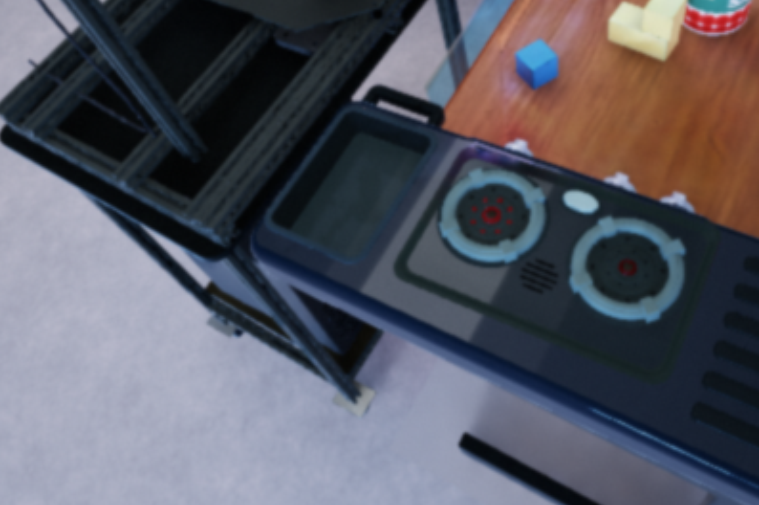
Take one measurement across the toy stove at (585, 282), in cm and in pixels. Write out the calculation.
Physical span ≈ 18.0 cm
Edges: (529, 401), (630, 191)
Span in pixels = √((630 − 529)² + (401 − 191)²) = 233 px
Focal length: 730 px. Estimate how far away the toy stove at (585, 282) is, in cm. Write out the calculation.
Distance = focal length × physical span ÷ span in pixels = 730 × 18.0 ÷ 233 = 56.4 cm
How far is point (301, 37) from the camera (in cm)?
80.3
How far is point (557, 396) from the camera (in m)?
0.51
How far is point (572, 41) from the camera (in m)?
0.73
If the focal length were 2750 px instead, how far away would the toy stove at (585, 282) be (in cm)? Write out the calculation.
Distance = focal length × physical span ÷ span in pixels = 2750 × 18.0 ÷ 233 = 212.4 cm
